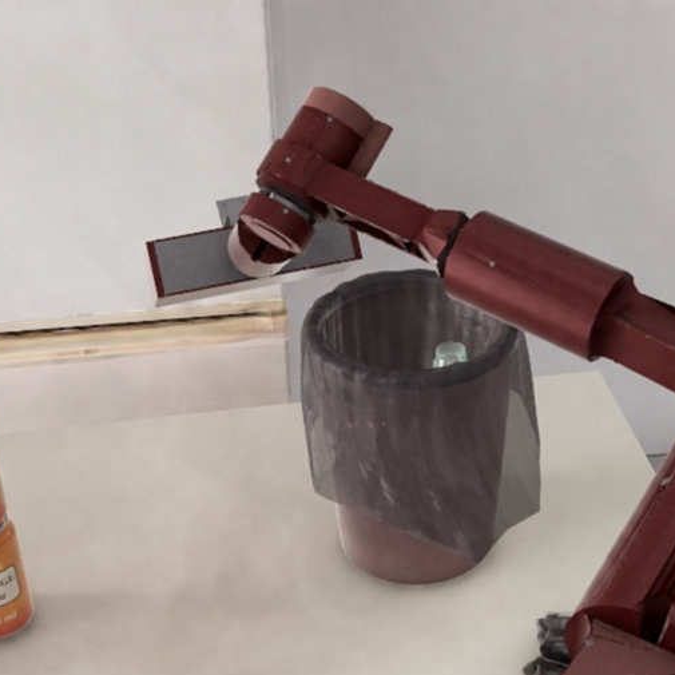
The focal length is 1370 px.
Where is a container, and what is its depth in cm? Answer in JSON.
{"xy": [444, 460], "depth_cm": 119.1}
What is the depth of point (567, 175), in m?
2.305
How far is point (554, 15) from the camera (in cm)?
215.2
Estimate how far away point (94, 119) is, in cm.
150.1
